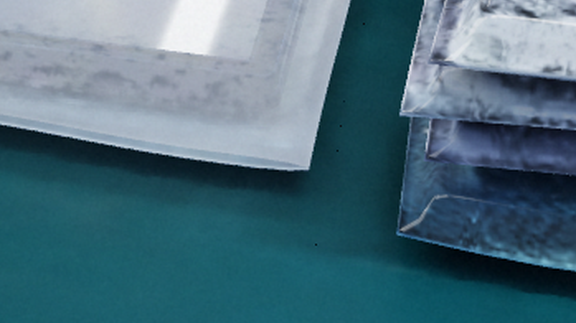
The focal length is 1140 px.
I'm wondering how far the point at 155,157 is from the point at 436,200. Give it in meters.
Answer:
~0.088 metres.
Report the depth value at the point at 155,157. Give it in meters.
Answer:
~0.344 metres.
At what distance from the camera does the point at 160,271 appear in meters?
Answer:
~0.315 metres.
